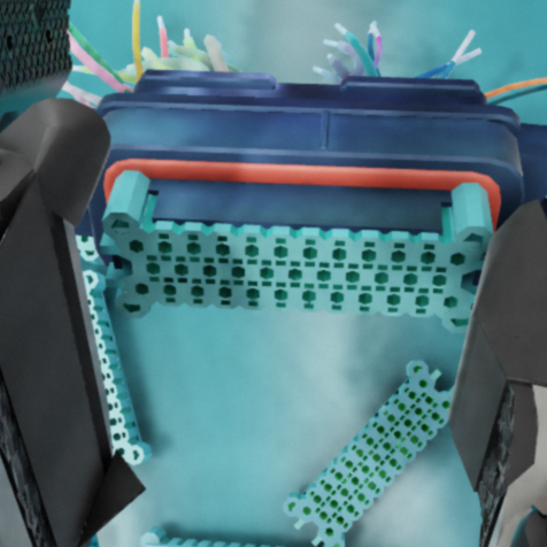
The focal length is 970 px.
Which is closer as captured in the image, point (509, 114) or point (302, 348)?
point (509, 114)

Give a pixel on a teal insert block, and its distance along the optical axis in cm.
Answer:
(347, 479), 23.7 cm

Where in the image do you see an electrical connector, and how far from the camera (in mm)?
(333, 171), 131 mm

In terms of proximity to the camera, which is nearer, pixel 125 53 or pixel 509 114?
pixel 509 114

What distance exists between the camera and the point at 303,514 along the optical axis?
237 millimetres

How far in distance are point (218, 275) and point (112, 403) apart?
12.1cm

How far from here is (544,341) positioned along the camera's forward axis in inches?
4.17

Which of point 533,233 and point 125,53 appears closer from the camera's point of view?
point 533,233

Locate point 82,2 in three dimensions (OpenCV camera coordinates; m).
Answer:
(-0.052, -0.073, 0.267)

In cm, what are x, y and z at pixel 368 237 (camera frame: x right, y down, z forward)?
(1.2, -0.5, 12.6)

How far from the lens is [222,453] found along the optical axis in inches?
9.94

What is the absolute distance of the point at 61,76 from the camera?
0.568 feet

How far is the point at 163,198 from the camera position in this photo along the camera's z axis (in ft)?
0.431

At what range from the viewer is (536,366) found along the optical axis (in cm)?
10.3

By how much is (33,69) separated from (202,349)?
113 mm

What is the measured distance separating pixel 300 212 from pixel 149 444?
14.1 centimetres

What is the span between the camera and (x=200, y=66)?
164mm

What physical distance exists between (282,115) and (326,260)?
2.3 centimetres

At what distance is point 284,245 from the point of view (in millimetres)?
127
